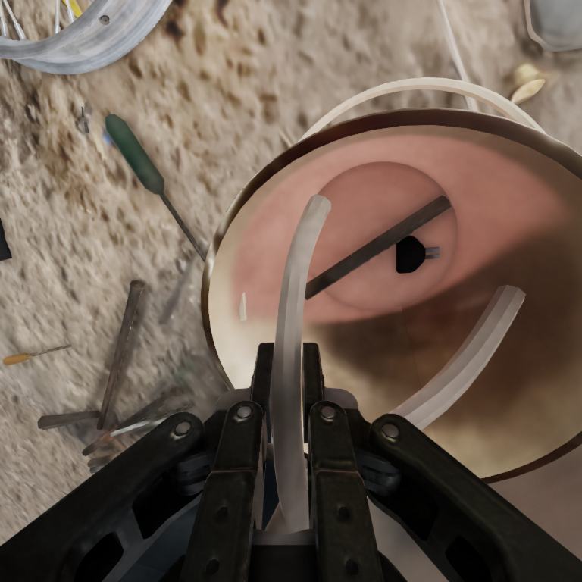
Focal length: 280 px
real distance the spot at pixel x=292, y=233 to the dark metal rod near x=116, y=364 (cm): 41.9
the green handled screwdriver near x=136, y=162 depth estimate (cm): 33.5
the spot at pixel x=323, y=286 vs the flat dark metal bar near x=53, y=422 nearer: spot at pixel x=323, y=286
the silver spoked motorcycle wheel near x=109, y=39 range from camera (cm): 29.5
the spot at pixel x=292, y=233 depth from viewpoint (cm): 29.7
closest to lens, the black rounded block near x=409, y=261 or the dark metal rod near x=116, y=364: black rounded block
